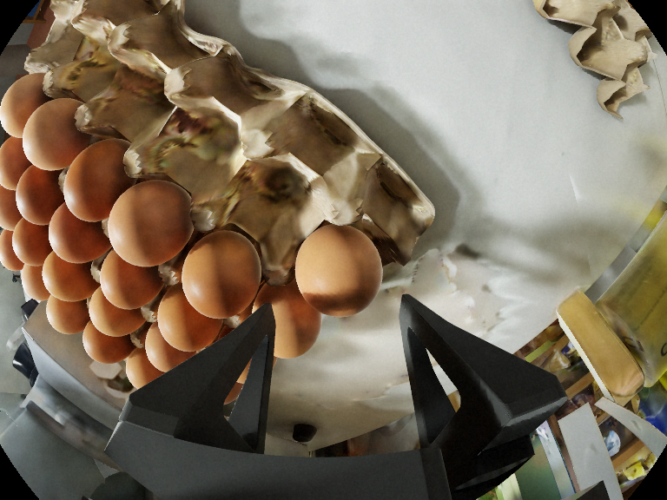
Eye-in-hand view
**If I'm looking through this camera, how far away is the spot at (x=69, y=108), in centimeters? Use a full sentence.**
From where the picture was taken, the spot at (x=69, y=108) is about 7.8 cm away.

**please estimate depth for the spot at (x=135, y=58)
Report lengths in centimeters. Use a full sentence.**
The estimated depth of the spot at (x=135, y=58) from the camera is 8.3 cm.

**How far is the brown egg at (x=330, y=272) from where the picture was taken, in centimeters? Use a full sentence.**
The brown egg at (x=330, y=272) has a depth from the camera of 11.1 cm.

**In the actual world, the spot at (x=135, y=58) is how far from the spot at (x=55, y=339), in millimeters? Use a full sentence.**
The spot at (x=135, y=58) and the spot at (x=55, y=339) sit about 276 mm from each other.

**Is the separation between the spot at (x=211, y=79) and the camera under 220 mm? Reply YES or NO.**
YES

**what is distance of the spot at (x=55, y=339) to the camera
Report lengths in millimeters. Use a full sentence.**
Measured from the camera, the spot at (x=55, y=339) is 154 mm away.

